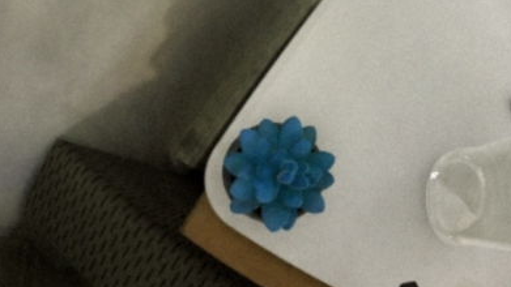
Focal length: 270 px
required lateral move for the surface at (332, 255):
Right
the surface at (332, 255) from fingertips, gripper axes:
Right 3.9 cm, then down 5.9 cm, then forward 7.0 cm
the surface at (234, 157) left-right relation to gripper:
Left
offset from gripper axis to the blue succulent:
Left 0.2 cm, then up 3.1 cm
